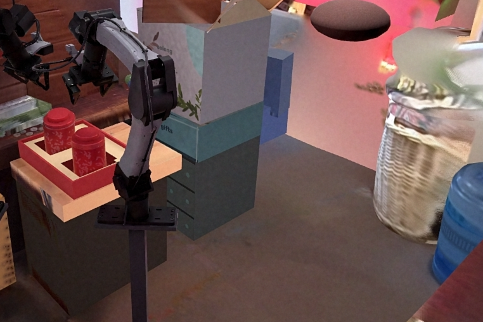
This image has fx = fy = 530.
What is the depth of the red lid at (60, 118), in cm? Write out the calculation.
Physical span ≈ 9.9 cm
Edges: (43, 118), (75, 118)
Span in the image = 75 - 43 = 32 px
Depth = focal length * physical span / span in the image = 530 * 9.9 / 32 = 164.0 cm
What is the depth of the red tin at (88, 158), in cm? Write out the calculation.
Physical span ≈ 9.4 cm
Edges: (72, 161), (105, 156)
Span in the image = sqrt((105 - 72)^2 + (161 - 156)^2) = 33 px
Depth = focal length * physical span / span in the image = 530 * 9.4 / 33 = 151.0 cm
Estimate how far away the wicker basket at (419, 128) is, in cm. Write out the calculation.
Physical span ≈ 77.7 cm
Edges: (393, 231), (466, 28)
Span in the image = sqrt((466 - 393)^2 + (231 - 28)^2) = 216 px
Depth = focal length * physical span / span in the image = 530 * 77.7 / 216 = 190.7 cm
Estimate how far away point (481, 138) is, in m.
1.742
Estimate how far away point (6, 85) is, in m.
1.810
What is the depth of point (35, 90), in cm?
189.6
